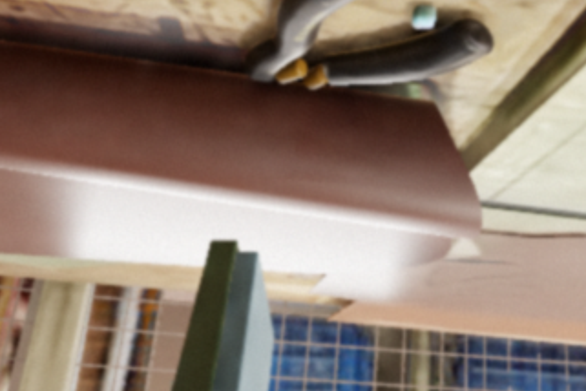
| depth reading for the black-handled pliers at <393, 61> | 38.3 cm |
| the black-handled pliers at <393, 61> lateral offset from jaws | Left by 0.2 cm |
